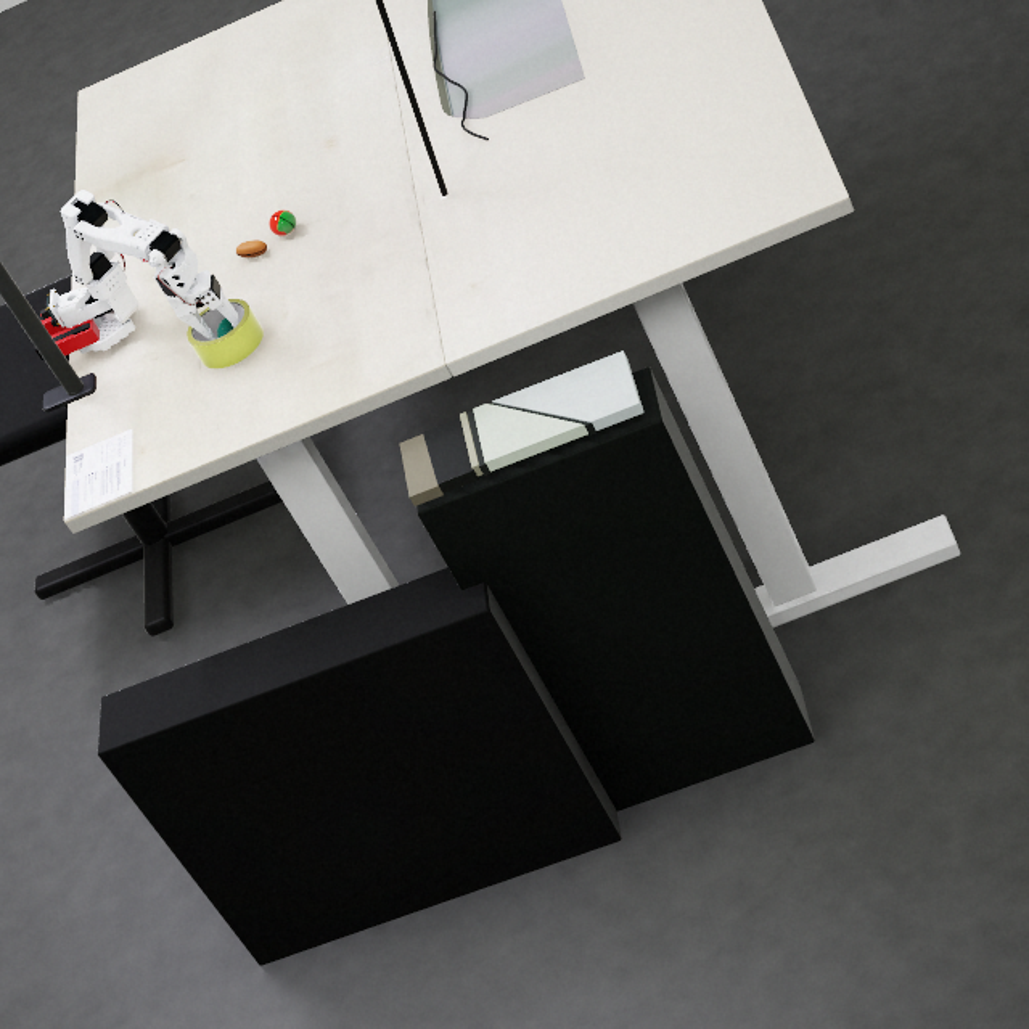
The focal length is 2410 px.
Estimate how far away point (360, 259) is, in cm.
344.5
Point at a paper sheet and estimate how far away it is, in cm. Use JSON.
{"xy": [105, 463], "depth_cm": 332.2}
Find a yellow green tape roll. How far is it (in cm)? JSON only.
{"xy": [235, 340], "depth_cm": 335.4}
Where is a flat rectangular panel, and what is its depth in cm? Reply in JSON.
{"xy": [516, 36], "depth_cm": 372.6}
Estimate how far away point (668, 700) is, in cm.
338.6
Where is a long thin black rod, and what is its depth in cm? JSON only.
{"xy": [441, 182], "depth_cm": 345.5}
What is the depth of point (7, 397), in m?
4.070
